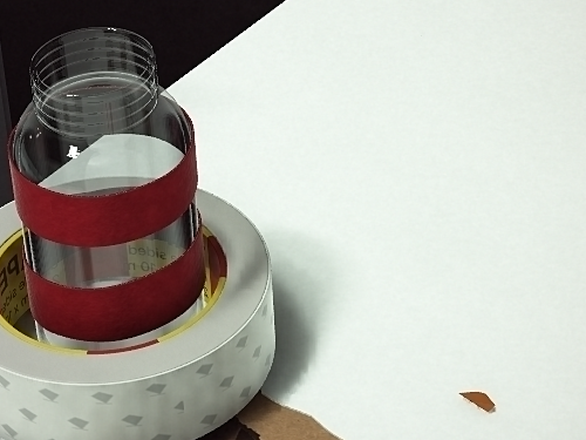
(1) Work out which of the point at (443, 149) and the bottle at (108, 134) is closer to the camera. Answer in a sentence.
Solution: The closer one is the bottle at (108, 134).
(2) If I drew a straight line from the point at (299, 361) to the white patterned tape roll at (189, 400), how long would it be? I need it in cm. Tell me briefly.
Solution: roughly 5.7 cm
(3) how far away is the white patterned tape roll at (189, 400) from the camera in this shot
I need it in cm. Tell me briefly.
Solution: 75.5 cm from the camera.
